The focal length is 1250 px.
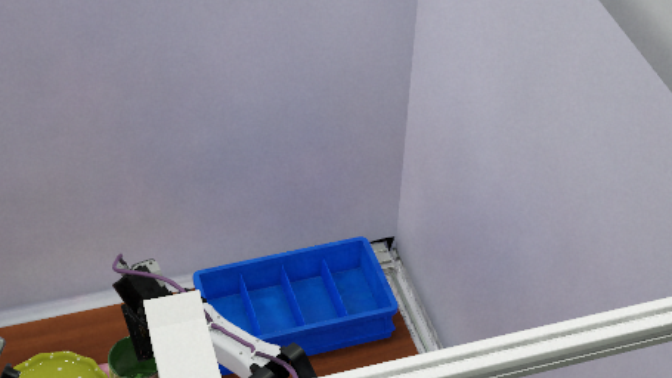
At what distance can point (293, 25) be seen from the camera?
2.162m

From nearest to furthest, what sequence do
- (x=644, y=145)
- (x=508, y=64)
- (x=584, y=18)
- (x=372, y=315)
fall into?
(x=644, y=145) < (x=584, y=18) < (x=508, y=64) < (x=372, y=315)

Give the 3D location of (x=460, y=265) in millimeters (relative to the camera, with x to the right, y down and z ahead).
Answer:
(222, 136, 2239)

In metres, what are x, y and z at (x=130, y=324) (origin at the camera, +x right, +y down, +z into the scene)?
(-0.344, 0.226, 2.099)

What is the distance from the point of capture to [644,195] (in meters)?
1.509

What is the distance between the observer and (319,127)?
2338 millimetres

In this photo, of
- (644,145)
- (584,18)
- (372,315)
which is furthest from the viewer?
(372,315)

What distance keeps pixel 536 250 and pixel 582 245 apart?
6.63 inches

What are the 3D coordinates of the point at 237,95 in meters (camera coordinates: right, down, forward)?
(-0.176, -0.167, 2.228)

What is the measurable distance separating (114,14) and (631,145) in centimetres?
91.9

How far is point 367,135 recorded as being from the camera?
238.6 centimetres

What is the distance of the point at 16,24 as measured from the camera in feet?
6.565

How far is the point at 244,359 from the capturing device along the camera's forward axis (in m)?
1.815

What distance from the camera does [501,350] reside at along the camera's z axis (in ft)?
3.715

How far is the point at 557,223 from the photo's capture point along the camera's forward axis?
1782 mm

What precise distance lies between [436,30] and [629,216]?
2.240 ft

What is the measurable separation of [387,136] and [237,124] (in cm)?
30.8

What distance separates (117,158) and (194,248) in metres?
0.293

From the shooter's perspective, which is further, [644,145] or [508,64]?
[508,64]

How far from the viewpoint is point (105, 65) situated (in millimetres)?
2104

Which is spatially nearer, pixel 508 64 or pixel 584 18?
pixel 584 18

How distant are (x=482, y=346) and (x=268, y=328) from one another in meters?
1.293
